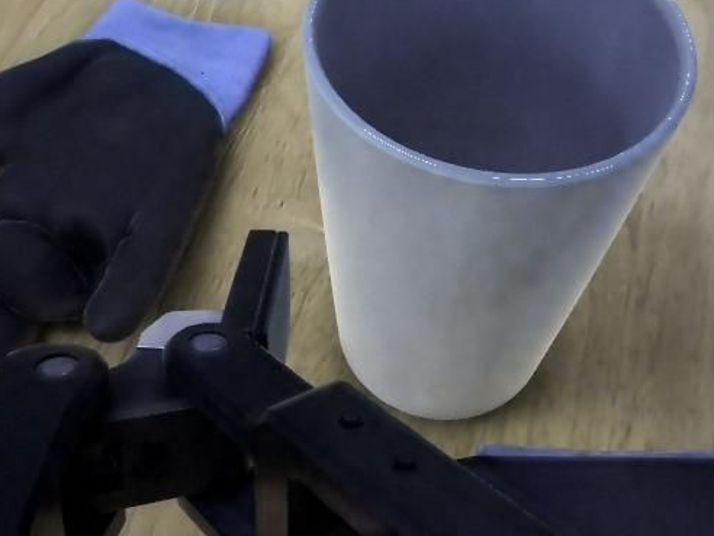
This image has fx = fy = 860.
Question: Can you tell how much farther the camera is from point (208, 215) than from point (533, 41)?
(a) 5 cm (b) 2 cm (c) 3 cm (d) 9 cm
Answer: (d)

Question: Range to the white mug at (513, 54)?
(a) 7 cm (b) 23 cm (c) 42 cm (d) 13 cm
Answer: (b)

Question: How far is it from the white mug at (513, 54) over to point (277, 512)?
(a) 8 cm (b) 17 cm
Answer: (b)

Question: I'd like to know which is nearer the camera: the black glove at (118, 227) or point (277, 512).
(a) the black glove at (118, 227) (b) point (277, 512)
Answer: (b)

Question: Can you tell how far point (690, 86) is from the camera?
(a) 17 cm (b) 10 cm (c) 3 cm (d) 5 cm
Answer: (a)

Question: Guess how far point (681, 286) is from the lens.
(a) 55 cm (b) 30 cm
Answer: (b)

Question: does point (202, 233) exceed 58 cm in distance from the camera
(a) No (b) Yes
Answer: (a)

